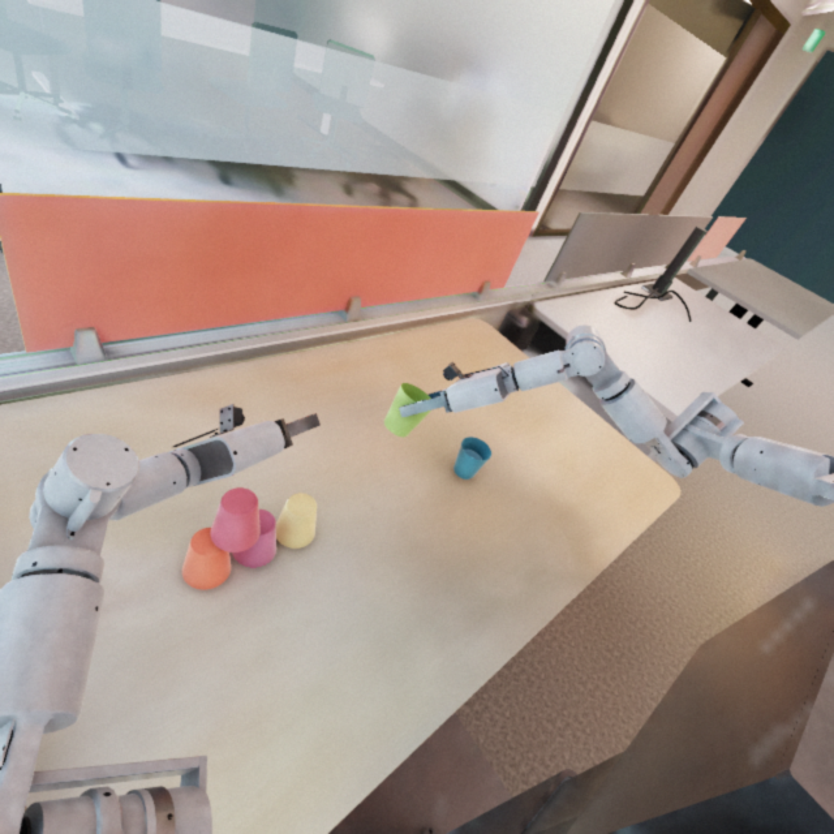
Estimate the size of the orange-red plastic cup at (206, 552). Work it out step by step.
Actual size ≈ 10.0 cm
Endpoints: (206, 528), (206, 588)
Size in the image = 588 - 528 = 60 px
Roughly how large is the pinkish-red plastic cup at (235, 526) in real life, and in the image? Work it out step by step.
Actual size ≈ 10.1 cm
Endpoints: (235, 488), (235, 552)
Size in the image = 552 - 488 = 64 px
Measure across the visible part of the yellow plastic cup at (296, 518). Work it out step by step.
Actual size ≈ 10.2 cm
Endpoints: (296, 494), (296, 548)
Size in the image = 548 - 494 = 54 px
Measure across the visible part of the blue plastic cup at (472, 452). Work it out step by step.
Actual size ≈ 10.2 cm
Endpoints: (456, 473), (483, 440)
Size in the image = sqrt((483 - 456)^2 + (473 - 440)^2) = 43 px
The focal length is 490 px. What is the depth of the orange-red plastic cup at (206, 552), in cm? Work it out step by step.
Distance from the camera = focal length * actual size / size in the image = 490 * 10.0 / 60 = 81.7 cm
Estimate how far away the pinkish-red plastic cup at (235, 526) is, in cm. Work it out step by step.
Distance from the camera = focal length * actual size / size in the image = 490 * 10.1 / 64 = 77.3 cm
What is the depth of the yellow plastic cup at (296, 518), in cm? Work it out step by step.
Distance from the camera = focal length * actual size / size in the image = 490 * 10.2 / 54 = 92.6 cm
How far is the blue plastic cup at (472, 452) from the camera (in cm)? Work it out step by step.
Distance from the camera = focal length * actual size / size in the image = 490 * 10.2 / 43 = 116.2 cm
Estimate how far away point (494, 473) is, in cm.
122.8
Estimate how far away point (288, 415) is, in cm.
115.1
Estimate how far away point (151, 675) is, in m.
0.691
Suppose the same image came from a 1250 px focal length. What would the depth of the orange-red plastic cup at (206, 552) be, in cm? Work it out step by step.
Distance from the camera = focal length * actual size / size in the image = 1250 * 10.0 / 60 = 208.3 cm
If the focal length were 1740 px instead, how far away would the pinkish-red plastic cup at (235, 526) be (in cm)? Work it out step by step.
Distance from the camera = focal length * actual size / size in the image = 1740 * 10.1 / 64 = 274.6 cm
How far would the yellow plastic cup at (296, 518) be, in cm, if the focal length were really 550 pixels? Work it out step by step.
Distance from the camera = focal length * actual size / size in the image = 550 * 10.2 / 54 = 103.9 cm
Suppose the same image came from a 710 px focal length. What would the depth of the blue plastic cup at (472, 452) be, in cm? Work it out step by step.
Distance from the camera = focal length * actual size / size in the image = 710 * 10.2 / 43 = 168.4 cm
